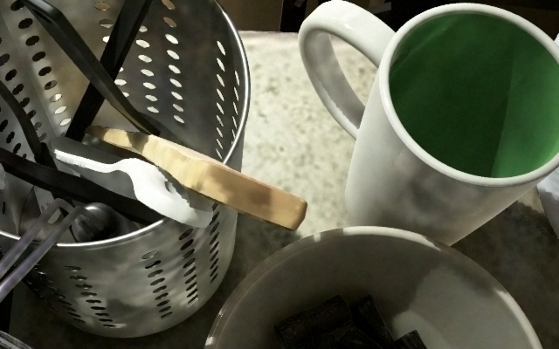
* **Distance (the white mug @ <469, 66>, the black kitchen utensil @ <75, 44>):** 19.7 centimetres.
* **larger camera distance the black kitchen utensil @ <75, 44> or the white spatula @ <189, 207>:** The black kitchen utensil.
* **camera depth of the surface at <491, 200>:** 34.3 centimetres.
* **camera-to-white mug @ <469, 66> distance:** 39.5 centimetres.
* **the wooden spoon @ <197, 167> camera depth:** 18.0 centimetres.
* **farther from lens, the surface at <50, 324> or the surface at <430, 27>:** The surface at <50, 324>.
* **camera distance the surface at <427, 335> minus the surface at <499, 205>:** 8.2 centimetres.
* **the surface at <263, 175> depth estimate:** 47.9 centimetres.
